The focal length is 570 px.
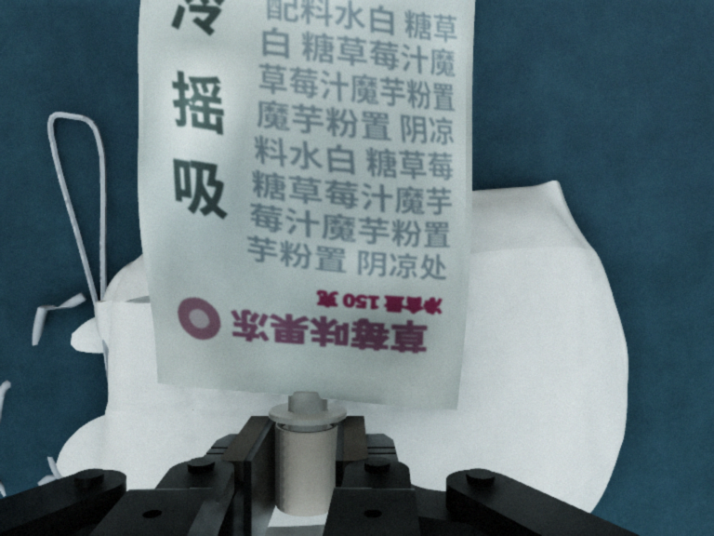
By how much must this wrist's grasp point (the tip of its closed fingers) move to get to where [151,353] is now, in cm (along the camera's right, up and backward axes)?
(-5.8, 2.0, -5.1)

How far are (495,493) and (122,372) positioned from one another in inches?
5.83

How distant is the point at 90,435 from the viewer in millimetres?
243

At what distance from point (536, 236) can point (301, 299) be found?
0.100 m

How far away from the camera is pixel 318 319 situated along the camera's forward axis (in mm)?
137

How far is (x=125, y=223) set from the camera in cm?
23.5

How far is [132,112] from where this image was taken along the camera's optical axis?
0.755 feet

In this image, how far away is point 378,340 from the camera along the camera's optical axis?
0.138 meters

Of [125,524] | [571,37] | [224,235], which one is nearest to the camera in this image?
[125,524]

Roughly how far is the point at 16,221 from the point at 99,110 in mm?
57

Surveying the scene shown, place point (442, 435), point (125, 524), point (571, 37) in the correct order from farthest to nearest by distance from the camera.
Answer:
point (571, 37), point (442, 435), point (125, 524)

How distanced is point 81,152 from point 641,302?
0.240 meters

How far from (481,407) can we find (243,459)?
9.4 centimetres

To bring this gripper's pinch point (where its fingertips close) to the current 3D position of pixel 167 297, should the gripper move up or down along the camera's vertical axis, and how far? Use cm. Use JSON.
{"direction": "up", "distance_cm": 4.2}

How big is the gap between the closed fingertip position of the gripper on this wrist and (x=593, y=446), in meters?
0.114

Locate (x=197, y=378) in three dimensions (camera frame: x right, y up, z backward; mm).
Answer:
(-40, -27, -141)

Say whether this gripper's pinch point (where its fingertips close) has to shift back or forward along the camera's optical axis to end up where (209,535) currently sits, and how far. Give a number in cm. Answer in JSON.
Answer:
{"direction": "back", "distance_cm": 5.9}

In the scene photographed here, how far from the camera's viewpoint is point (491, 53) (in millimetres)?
228

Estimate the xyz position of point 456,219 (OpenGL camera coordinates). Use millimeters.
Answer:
(24, 12, -139)

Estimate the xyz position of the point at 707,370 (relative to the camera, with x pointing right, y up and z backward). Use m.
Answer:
(0.149, -0.044, -0.242)

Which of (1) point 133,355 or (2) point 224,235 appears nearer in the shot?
(2) point 224,235

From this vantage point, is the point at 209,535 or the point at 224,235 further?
the point at 224,235

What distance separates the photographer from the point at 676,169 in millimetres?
233

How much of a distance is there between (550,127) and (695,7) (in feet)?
0.240

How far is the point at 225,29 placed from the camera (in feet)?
0.435

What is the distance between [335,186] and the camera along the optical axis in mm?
131

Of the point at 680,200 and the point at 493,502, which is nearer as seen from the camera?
the point at 493,502
